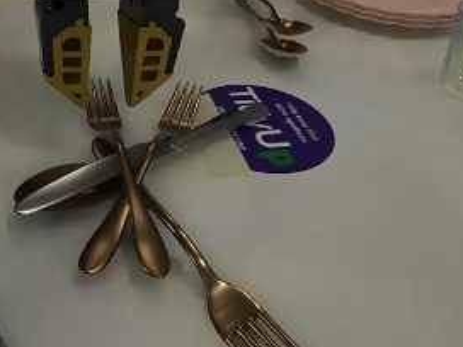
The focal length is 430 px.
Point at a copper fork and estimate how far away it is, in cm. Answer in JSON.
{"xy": [225, 312], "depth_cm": 22.1}
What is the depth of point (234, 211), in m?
0.281
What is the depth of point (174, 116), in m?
0.350
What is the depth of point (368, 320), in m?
0.228
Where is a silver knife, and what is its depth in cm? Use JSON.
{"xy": [99, 176], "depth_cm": 26.7}
